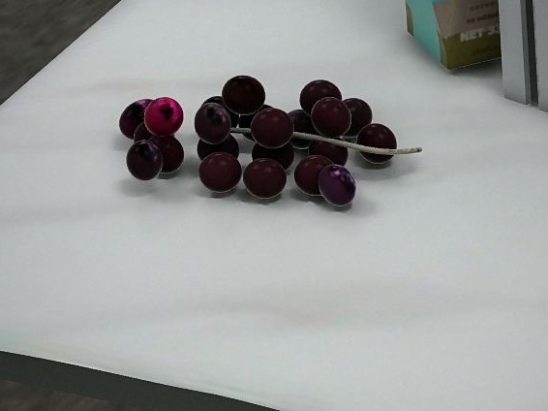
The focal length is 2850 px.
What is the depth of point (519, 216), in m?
1.311
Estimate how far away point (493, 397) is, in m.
1.184
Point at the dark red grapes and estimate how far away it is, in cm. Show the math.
Pixel: (277, 148)
Opposite edges: (194, 129), (421, 151)
Size in the image = sqrt((421 - 194)^2 + (151 - 129)^2) = 228 px
True size: about 10.7 cm
Depth = focal length * true size / size in the image = 2850 * 10.7 / 228 = 133.7 cm
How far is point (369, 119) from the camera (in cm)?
138.3
